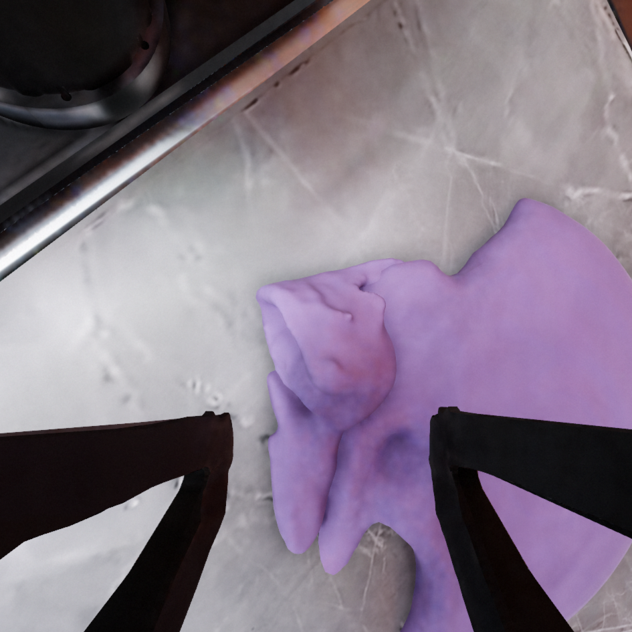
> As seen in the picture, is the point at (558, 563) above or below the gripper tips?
Below.
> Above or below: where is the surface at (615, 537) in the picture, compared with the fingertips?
Below.
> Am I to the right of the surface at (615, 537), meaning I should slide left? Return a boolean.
False
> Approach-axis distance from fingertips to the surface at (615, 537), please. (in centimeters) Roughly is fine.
Roughly 7 cm.
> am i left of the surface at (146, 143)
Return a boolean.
False
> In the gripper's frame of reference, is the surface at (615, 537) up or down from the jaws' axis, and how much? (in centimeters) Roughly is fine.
8 cm down.
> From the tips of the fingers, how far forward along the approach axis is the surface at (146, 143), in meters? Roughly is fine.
Approx. 0.05 m.
